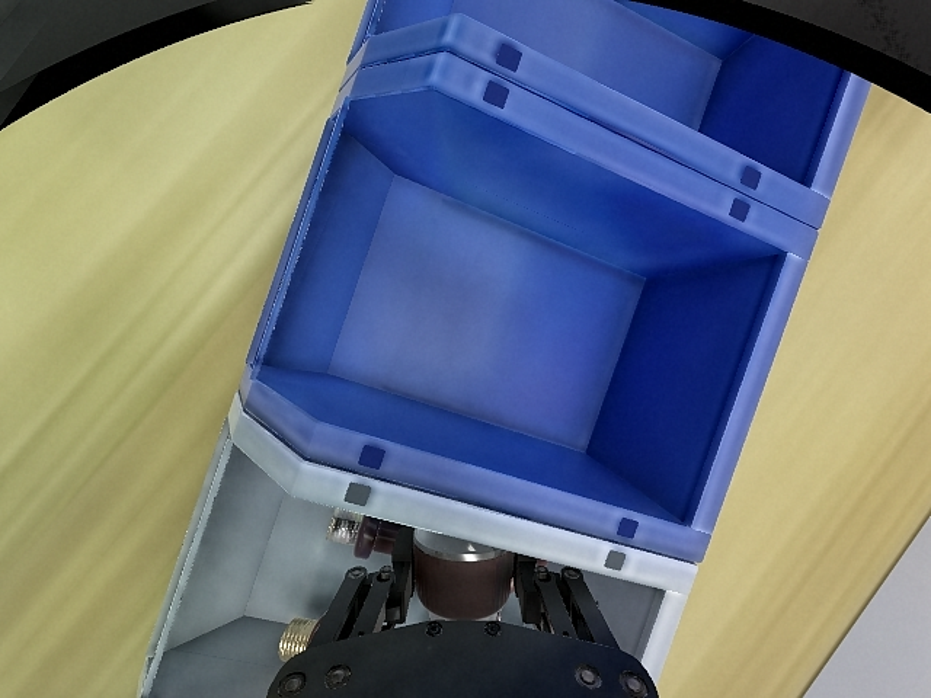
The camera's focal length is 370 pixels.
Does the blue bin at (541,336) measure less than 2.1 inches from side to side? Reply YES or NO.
NO
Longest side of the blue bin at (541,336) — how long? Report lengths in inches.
About 7 inches.
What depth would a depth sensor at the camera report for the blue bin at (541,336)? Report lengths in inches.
About 8 inches.
